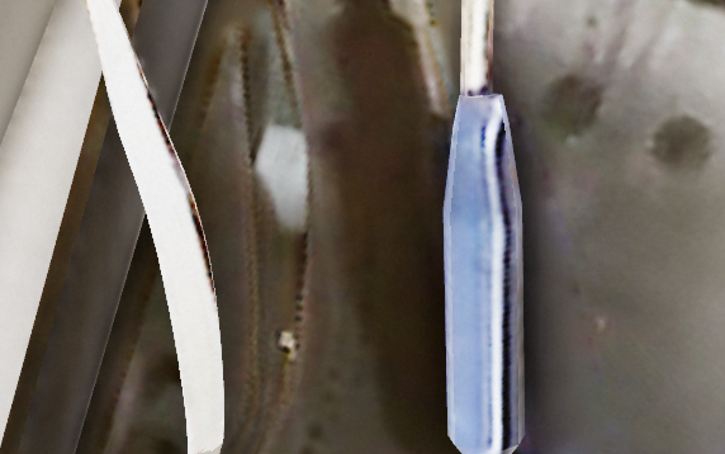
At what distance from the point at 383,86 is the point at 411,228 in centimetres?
2.6

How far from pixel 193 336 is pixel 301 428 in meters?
0.04

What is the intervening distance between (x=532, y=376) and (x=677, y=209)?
0.04 meters

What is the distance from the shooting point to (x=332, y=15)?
0.16 metres

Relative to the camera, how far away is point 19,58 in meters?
0.16

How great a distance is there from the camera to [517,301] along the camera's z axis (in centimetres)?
15.1

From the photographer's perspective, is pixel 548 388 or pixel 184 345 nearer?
pixel 184 345

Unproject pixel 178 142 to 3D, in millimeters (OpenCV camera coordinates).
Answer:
(-33, -15, 164)

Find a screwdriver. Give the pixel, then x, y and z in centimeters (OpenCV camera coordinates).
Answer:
[487,216], at (2.0, -0.2, 14.5)

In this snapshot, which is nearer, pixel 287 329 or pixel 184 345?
pixel 184 345

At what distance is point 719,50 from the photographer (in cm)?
14.9

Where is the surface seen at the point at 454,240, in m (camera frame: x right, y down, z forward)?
(0.015, 0.002, 0.149)

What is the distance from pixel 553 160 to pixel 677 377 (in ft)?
0.15

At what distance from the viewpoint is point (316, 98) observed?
15.9 centimetres

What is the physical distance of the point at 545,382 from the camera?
166 millimetres

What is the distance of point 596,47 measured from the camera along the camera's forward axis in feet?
0.50

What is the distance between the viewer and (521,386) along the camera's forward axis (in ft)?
0.51
